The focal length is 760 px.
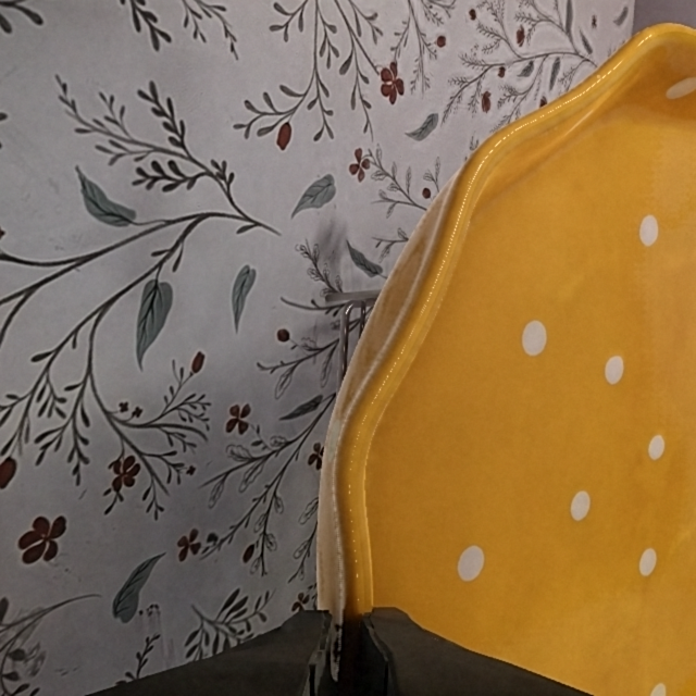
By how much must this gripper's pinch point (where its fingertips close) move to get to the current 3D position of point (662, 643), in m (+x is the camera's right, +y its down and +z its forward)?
(0.079, 0.026, 0.069)

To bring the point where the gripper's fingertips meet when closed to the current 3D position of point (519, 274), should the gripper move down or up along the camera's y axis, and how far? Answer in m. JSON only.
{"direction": "up", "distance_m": 0.063}

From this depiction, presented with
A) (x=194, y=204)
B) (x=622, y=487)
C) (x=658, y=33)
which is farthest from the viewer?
(x=194, y=204)

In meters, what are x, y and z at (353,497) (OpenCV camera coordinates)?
(0.001, 0.022, 0.111)

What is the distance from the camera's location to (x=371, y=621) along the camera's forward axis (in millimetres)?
102

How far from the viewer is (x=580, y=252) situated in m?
0.157

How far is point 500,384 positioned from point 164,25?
7.39 inches

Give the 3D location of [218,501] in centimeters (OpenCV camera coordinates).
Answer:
(-5.5, 6.5, 32.1)

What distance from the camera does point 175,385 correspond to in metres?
0.292

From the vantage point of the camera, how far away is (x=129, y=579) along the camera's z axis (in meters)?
0.289

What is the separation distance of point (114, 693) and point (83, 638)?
23.8 cm

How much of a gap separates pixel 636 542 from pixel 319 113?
22.7 cm

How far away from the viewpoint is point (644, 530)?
0.595 feet

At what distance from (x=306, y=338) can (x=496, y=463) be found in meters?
0.207

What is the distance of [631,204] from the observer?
0.542 feet

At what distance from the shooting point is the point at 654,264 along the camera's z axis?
0.172 meters

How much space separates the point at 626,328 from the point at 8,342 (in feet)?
0.587

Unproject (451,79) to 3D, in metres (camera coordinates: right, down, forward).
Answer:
(0.056, -0.145, 0.414)

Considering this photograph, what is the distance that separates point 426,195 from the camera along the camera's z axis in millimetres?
412

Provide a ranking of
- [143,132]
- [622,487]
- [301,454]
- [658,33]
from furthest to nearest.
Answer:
[301,454], [143,132], [622,487], [658,33]

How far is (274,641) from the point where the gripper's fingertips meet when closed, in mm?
35

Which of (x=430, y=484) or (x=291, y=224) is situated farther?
(x=291, y=224)

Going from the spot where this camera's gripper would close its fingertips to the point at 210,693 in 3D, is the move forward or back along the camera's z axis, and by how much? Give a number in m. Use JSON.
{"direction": "back", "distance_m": 0.059}

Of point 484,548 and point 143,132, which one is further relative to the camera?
point 143,132

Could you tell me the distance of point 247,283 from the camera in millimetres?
314

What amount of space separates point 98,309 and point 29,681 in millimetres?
129

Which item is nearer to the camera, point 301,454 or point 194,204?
point 194,204
